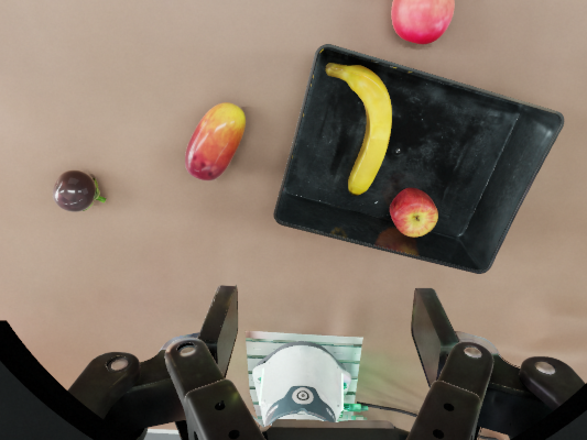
[request] Tell me the distance between the spot at column 230, row 315 and the red apple seen at column 408, row 208.
Options: 9.0 inches | 13.3 inches | 19.8 inches
[reply] 19.8 inches
[request] the depth at the mangosteen seen at column 75, row 190?
Options: 25.6 inches | 16.0 inches
[reply] 25.6 inches
[request] So how far is the yellow banana seen at column 372, row 99 from the spot at column 580, row 173?
Options: 7.3 inches | 14.1 inches
[reply] 14.1 inches
